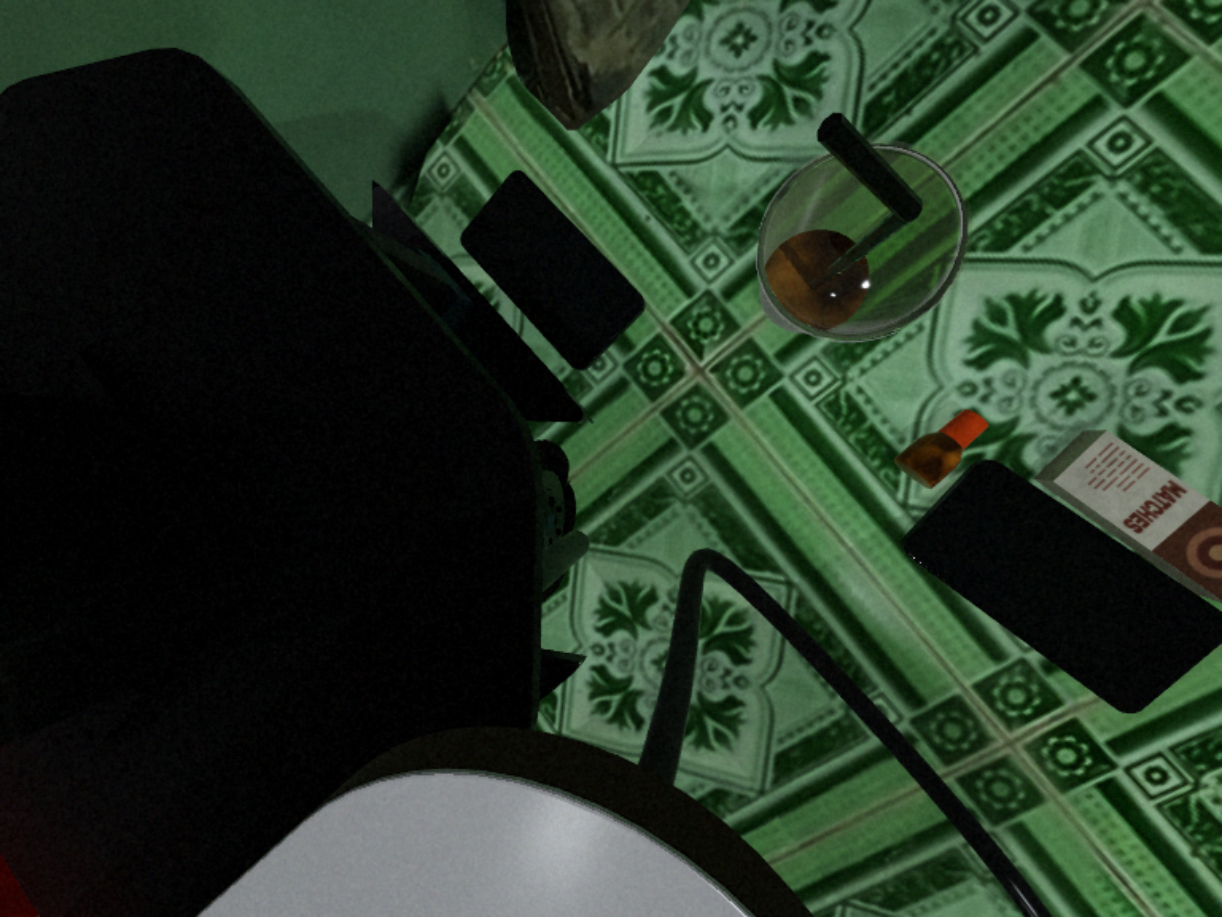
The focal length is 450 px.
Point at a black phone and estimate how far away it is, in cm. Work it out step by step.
Location: (1033, 573)
Opposite edges: (1024, 642), (1104, 532)
Span in pixels = √((1104 − 1024)² + (642 − 532)²) = 136 px
True span ≈ 10.8 cm
Depth = focal length × true span ÷ span in pixels = 450 × 10.8 ÷ 136 = 35.7 cm
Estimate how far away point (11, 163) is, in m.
0.282
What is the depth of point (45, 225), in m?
0.278
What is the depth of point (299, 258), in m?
0.233
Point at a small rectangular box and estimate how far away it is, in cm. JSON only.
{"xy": [1152, 518], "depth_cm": 34.5}
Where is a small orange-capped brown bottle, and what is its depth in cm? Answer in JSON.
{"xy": [937, 457], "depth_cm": 36.7}
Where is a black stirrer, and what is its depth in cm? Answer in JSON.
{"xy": [864, 171], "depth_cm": 15.8}
